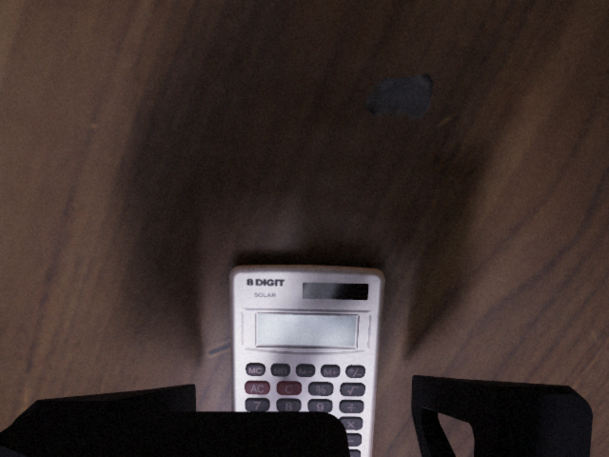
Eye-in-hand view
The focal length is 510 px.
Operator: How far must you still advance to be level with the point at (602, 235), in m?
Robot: 0.012 m
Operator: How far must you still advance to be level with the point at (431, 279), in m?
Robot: 0.014 m
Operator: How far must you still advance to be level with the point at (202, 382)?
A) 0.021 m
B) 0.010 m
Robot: A) 0.021 m
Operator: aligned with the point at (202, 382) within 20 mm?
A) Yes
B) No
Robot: B) No
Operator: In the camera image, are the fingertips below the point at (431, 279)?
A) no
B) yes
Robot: B) yes
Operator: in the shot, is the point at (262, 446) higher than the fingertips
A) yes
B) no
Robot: B) no
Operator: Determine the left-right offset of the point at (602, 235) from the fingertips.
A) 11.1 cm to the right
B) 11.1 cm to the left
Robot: A) 11.1 cm to the right
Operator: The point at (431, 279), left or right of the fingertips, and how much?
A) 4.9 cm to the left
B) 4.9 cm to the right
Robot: B) 4.9 cm to the right
